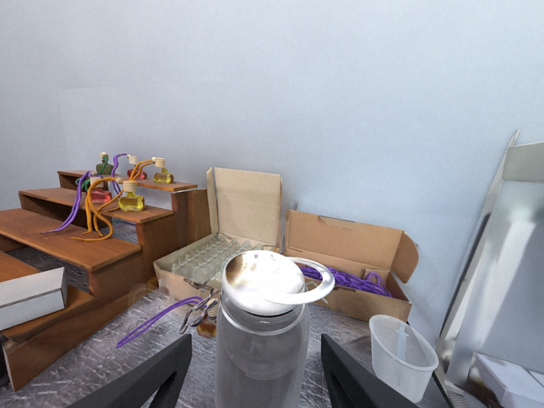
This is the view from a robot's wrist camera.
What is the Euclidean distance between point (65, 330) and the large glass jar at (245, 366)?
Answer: About 27.9 cm.
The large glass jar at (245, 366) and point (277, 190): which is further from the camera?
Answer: Point (277, 190), by depth.
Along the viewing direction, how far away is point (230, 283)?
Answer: 16.0 cm, roughly.
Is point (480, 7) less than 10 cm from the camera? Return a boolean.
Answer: False
